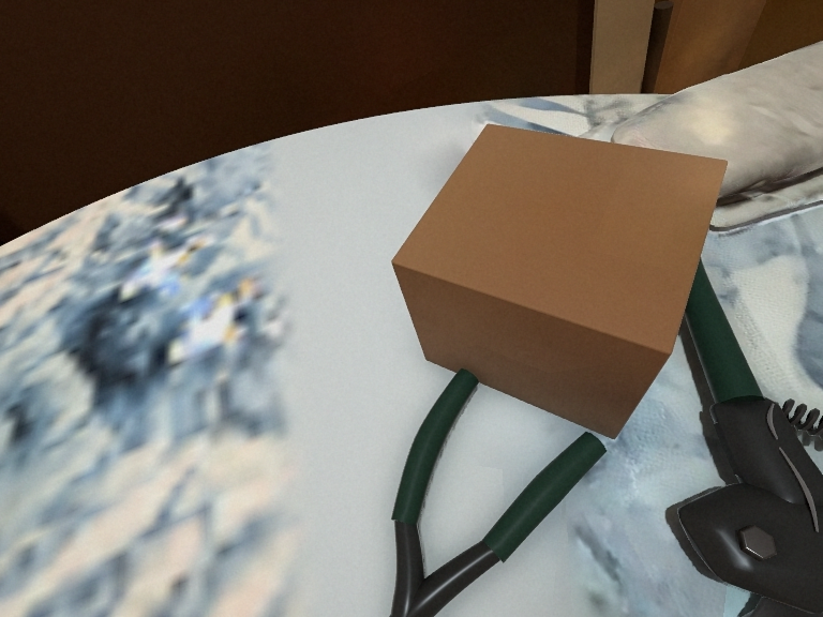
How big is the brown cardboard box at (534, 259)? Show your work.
True size ≈ 9.1 cm
Opposite edges: (415, 225), (686, 304)
Apparent size = √((686 - 415)² + (304 - 225)²) = 282 px
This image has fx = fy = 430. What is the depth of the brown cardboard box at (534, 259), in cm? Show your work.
Distance = focal length × true size / apparent size = 430 × 9.1 / 282 = 13.9 cm
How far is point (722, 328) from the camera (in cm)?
17.7
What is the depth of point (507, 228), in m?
0.152
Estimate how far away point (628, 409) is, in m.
0.153
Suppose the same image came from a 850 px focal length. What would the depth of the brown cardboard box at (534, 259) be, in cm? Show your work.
Distance = focal length × true size / apparent size = 850 × 9.1 / 282 = 27.4 cm
